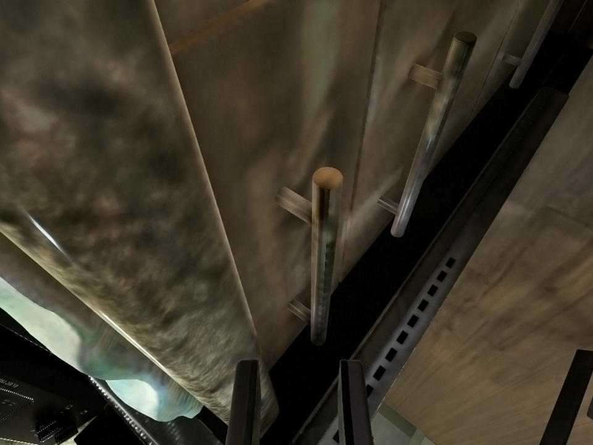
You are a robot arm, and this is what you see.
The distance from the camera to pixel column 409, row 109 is 27.1 cm.
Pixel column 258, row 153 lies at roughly 14.7 cm from the camera.
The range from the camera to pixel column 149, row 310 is 9.1 cm.
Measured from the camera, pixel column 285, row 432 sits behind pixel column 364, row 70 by 13.6 cm.
